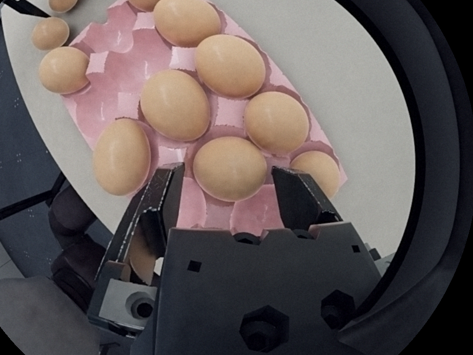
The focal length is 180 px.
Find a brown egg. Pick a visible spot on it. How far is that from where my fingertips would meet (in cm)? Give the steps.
Where the fingertips would meet: at (229, 167), depth ≈ 10.8 cm
Brown egg: at (239, 161), depth ≈ 9.1 cm
Ahead = object depth - fingertip depth = 9.1 - 10.8 = -1.7 cm
Right of the fingertips ≈ 0.3 cm
Down from the fingertips ≈ -0.3 cm
Distance = √(ahead² + right² + down²) = √((-1.7)² + 0.3² + (-0.3)²) = 1.8 cm
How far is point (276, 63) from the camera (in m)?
0.132
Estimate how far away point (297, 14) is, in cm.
12.4
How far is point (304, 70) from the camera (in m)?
0.133
